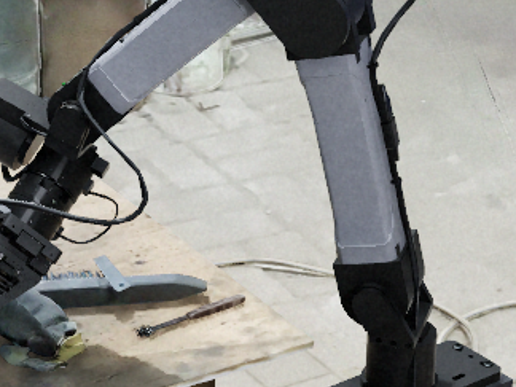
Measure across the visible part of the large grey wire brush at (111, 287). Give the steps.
True span: about 17.7 cm
Endpoints: (36, 291), (206, 282)
Span in the image = sqrt((206 - 36)^2 + (291 - 282)^2) = 170 px
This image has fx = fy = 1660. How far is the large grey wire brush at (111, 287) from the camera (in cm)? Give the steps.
Depth = focal length * true span / span in the image = 1660 * 17.7 / 170 = 172.8 cm
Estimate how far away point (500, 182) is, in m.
3.036
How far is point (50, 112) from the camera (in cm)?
153.5
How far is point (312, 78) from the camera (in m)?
1.413
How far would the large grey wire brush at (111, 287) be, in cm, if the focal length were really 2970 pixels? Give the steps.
Depth = focal length * true span / span in the image = 2970 * 17.7 / 170 = 309.2 cm
